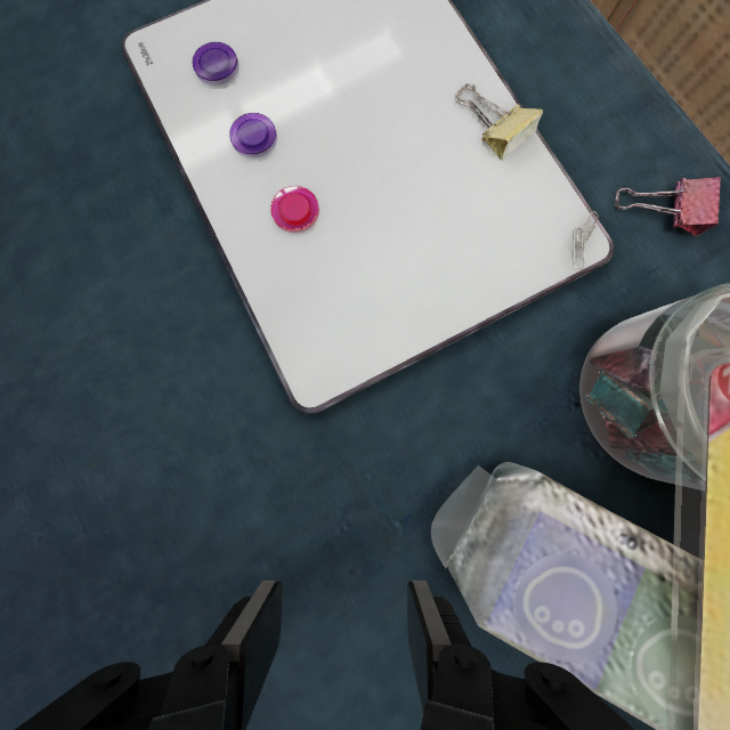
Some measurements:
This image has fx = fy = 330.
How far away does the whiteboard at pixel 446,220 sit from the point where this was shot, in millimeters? 212
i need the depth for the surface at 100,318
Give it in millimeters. 208
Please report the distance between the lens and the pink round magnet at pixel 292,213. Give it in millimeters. 204
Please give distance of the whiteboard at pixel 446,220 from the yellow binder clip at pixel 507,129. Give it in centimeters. 6.9
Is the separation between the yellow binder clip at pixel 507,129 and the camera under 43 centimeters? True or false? True
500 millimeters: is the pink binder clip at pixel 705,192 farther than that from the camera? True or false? False
